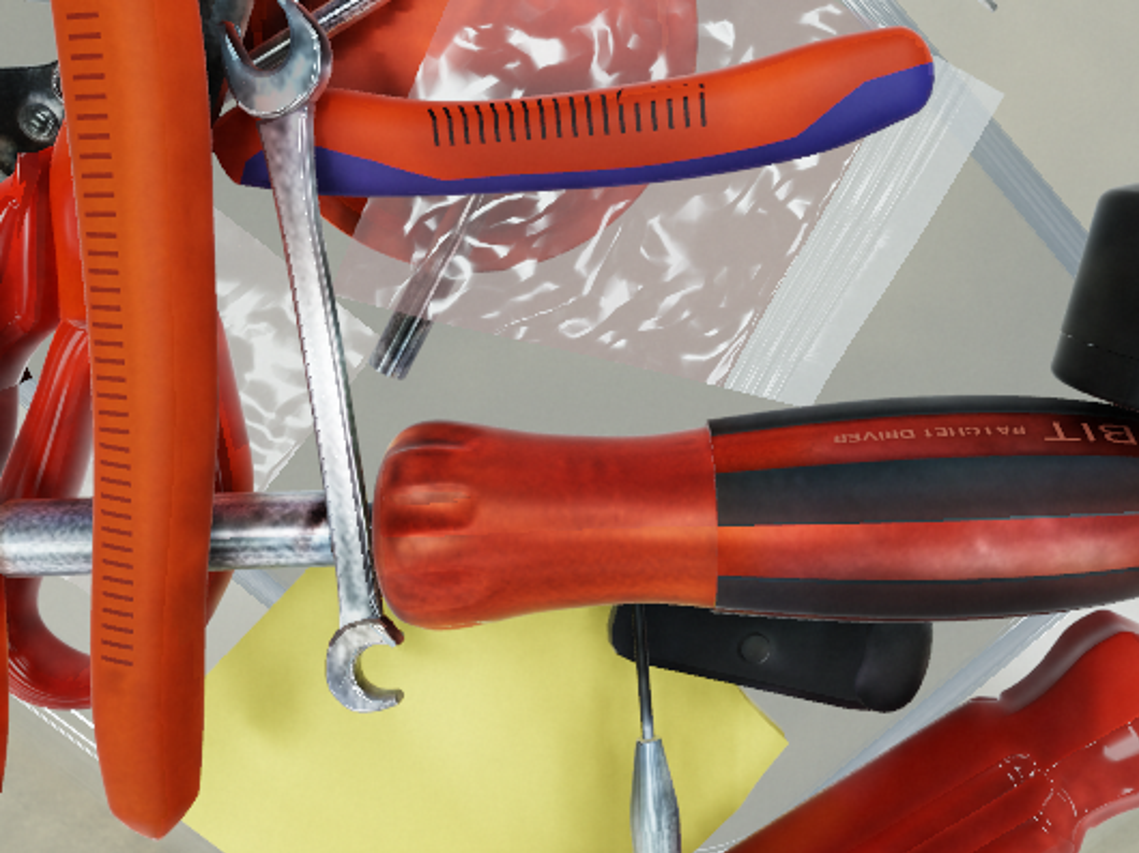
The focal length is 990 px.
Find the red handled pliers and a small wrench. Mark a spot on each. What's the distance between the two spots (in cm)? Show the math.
Red handled pliers: at (147, 497), depth ~ 11.2 cm
Small wrench: at (312, 293), depth ~ 12.0 cm
Difference in the image plane ~ 2.9 cm
Depth difference = 12.0 - 11.2 = 0.8 cm
Straight-line distance = sqrt(difference in the image plane**2 + depth difference**2) = sqrt(2.9**2 + 0.8**2) = 3.0 cm
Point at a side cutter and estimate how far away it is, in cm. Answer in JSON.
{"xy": [809, 99], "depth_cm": 11.1}
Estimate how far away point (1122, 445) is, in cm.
12.9
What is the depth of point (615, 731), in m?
0.157
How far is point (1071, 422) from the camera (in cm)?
13.1
